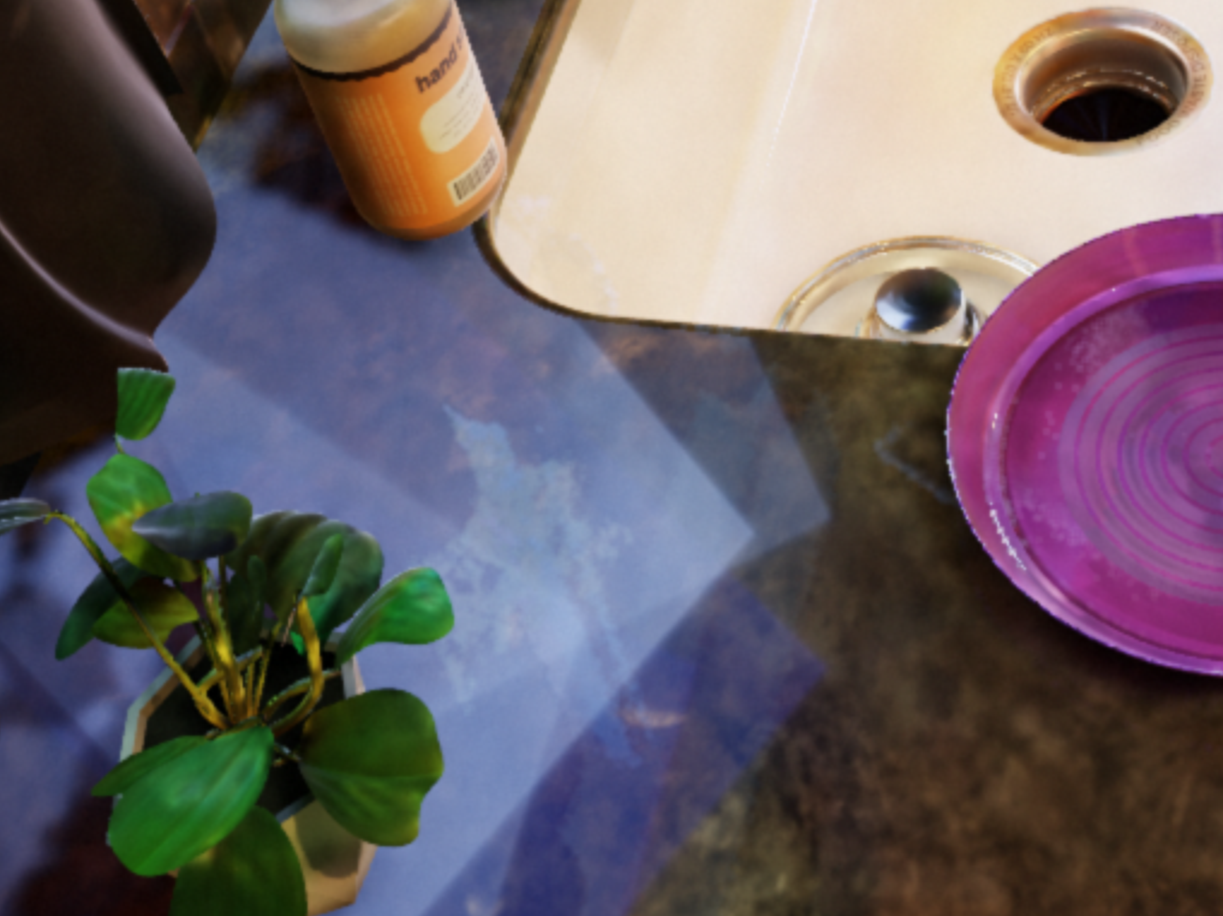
the sink drain, width
Answer in cm. Leave out the unit. 11.5
Please determine how far apart the orange hand soap bottle near (368, 106) and the green plant near (287, 748) are. Answer in cm. Leave out the unit. 26.9
What's the distance from my viewpoint to the orange hand soap bottle near (368, 106) (cm)? Leave out the unit. 80.6
Which one's further back, the purple plate near (1216, 484) or the sink drain? sink drain
How far is it from the purple plate near (1216, 484) over to the sink drain near (1080, 106) (cm)? Leave out the unit. 53.7
